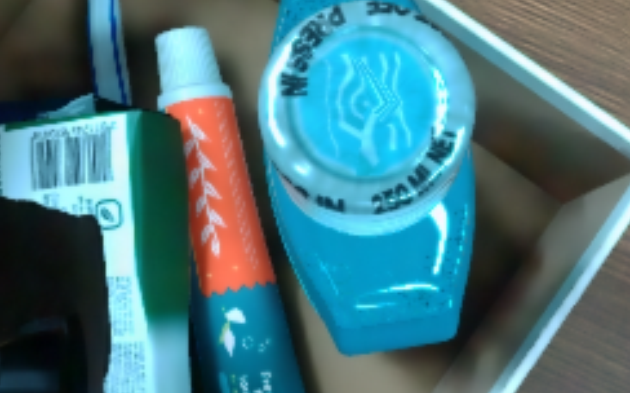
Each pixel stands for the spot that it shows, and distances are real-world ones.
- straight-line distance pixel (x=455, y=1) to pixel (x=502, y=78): 96 mm
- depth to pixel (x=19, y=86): 326 mm
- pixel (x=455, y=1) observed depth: 323 mm
